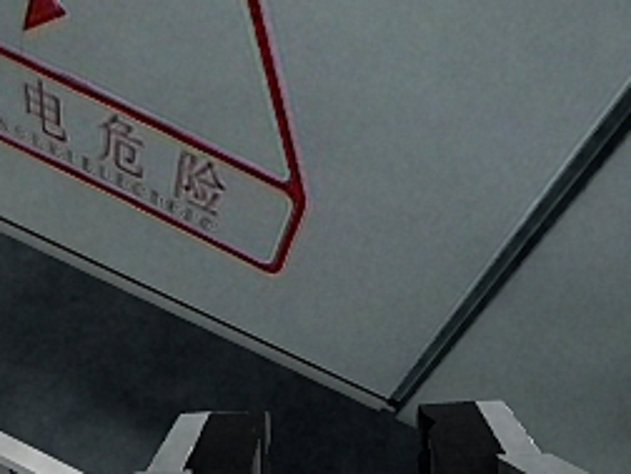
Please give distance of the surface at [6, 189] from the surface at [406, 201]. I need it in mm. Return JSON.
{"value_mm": 181}
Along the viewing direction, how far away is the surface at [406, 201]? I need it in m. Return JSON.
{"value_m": 0.145}
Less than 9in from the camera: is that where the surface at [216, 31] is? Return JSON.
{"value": true}
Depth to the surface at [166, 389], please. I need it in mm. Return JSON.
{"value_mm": 1138}
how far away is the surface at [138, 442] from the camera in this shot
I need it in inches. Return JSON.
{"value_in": 41.9}
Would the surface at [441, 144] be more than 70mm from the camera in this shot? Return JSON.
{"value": true}
